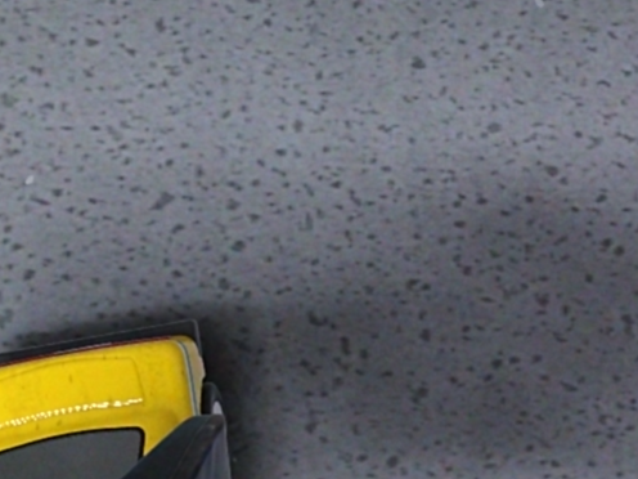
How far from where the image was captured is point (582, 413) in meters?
0.199

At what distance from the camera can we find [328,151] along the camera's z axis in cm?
20.7

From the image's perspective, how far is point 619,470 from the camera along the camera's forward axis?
0.198 m

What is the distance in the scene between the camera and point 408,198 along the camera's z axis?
20.5 cm

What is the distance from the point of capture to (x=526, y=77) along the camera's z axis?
206 mm

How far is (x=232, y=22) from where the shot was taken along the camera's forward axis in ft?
0.693

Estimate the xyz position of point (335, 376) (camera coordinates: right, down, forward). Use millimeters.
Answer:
(4, 28, 204)

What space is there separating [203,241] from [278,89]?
0.035 m

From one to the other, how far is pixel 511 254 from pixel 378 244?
2.8cm

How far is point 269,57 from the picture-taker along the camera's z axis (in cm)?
21.0

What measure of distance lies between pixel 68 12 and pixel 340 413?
100mm

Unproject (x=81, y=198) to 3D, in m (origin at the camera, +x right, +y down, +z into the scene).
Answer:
(-0.048, -0.008, 0.210)

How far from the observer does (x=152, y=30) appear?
0.212 m

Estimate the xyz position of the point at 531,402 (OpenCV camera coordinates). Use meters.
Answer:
(0.043, 0.033, 0.200)

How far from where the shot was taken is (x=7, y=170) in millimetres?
212
